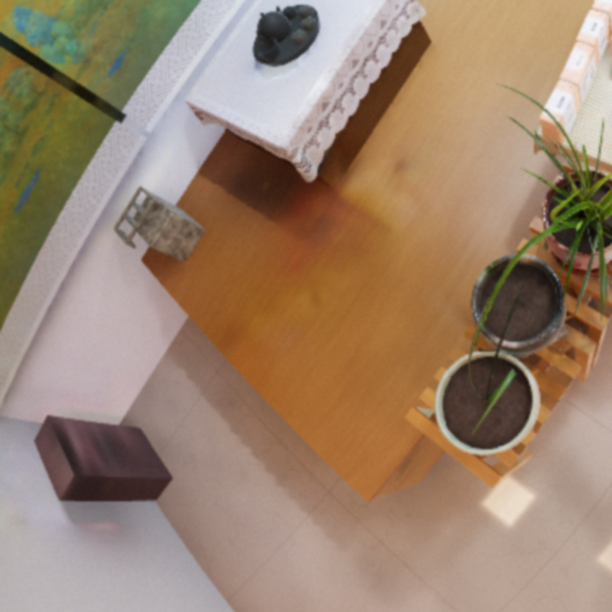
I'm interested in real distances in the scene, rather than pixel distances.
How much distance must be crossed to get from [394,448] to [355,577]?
763mm

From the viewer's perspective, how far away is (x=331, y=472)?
71.20 inches

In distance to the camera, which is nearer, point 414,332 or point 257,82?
point 414,332

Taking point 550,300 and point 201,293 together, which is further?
point 201,293

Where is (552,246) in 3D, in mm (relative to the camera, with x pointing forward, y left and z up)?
(769, -440, 93)

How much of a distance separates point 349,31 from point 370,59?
4.34 inches

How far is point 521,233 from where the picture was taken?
119.4 centimetres

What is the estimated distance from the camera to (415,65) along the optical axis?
4.924 feet

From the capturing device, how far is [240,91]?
1.477 meters

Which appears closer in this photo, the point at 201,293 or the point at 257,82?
the point at 257,82

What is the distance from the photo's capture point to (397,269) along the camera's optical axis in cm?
137.4

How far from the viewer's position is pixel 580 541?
126.7 centimetres

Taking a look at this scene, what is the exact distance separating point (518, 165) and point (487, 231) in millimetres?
221

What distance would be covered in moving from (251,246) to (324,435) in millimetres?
727

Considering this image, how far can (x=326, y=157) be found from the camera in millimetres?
1458

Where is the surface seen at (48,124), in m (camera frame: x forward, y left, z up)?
(1.424, 0.915, 0.619)

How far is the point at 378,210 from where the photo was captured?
1.456 meters
